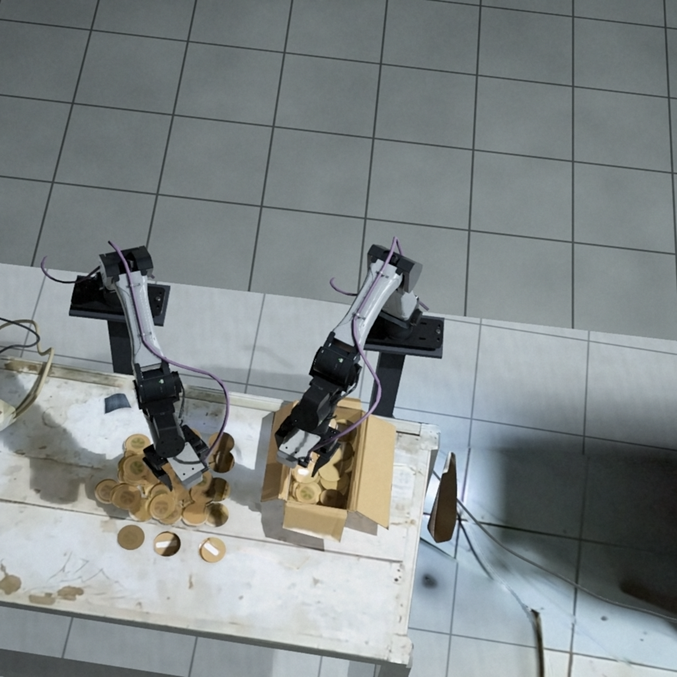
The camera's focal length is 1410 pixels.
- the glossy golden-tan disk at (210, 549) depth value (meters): 2.83
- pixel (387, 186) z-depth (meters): 4.11
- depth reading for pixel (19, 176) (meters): 4.03
